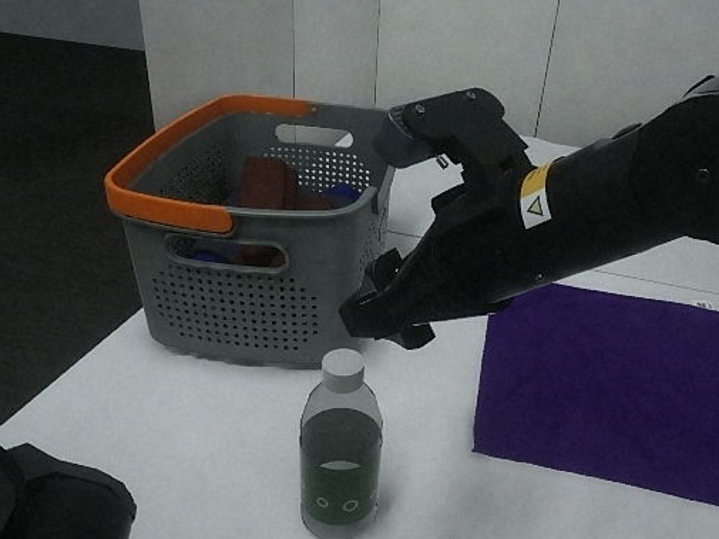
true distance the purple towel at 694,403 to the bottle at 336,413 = 17 inches
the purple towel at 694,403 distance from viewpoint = 25 inches
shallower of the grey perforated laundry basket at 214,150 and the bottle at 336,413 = the bottle
